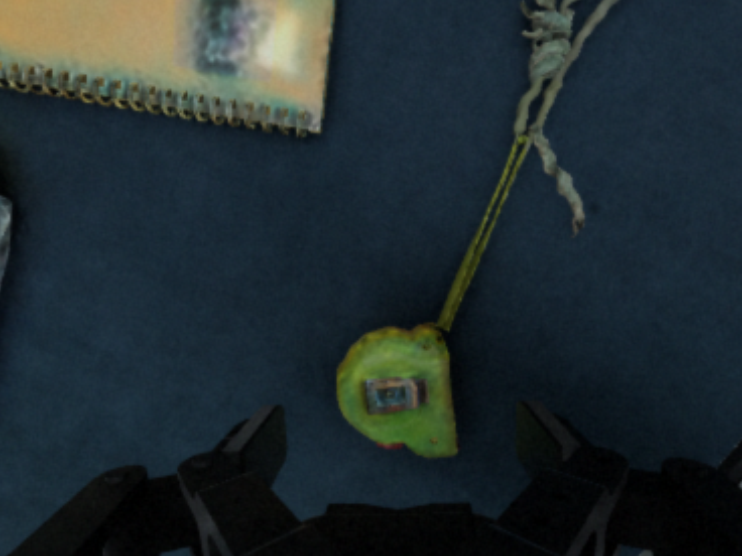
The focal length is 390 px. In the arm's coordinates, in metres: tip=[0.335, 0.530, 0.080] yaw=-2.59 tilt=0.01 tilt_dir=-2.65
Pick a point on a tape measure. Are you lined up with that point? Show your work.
Tape measure: pixel (414, 409)
Spot straight below the gripper: (398, 369)
Error right in the picture ≈ 0.009 m
Error up in the picture ≈ -0.024 m
Picture right, in the arm's axes = (cos(yaw), sin(yaw)) = (cos(-2.59), sin(-2.59)) = (-0.852, -0.524)
Picture up, in the arm's axes = (-sin(yaw), cos(yaw)) = (0.524, -0.852)
Move = error right × picture right + error up × picture up = 0.009 × (-0.852, -0.524) + (-0.024) × (0.524, -0.852) = (-0.020, 0.016) m
Target = tip + move = (0.335, 0.530) + (-0.020, 0.016) = (0.315, 0.546) m
Length of the move = √((-0.020)² + 0.016²) = 0.026 m
Lined up (within 0.02 m)? 0.026 ≥ 0.02, so no
